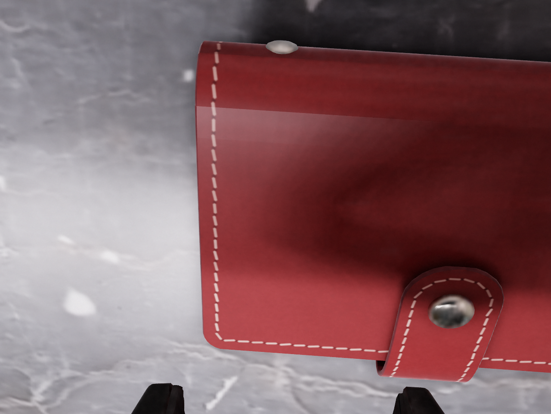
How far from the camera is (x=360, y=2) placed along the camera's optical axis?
0.137 meters

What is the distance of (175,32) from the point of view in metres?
0.141

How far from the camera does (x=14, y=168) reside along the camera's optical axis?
0.155 metres

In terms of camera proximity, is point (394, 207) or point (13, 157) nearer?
point (394, 207)

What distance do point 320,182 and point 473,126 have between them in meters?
0.030

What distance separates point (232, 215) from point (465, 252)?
49 mm

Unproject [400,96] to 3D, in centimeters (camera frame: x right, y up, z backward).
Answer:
(2.2, 2.0, -11.5)

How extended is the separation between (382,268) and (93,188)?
0.072m

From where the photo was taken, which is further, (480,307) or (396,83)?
(480,307)

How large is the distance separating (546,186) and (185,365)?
0.341ft

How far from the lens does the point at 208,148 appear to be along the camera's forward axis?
0.397 feet

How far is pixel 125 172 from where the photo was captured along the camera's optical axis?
0.154 metres

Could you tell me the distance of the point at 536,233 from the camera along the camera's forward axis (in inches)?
5.05

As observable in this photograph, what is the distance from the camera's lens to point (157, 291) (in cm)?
16.7

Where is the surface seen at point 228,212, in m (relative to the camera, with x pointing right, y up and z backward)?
(-0.010, -0.001, -0.130)

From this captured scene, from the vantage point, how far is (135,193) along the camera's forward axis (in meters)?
0.156

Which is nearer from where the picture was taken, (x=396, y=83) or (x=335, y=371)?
(x=396, y=83)
